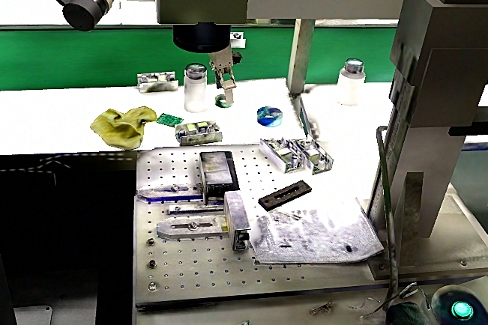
Could you tell me the width of the small white jar at (351,84)? Reply in plain English. Roughly 2.5 inches.
how far apart the yellow cloth at (122,135) and the metal clamp bar at (151,195)
Reply in plain English. roughly 9.7 inches
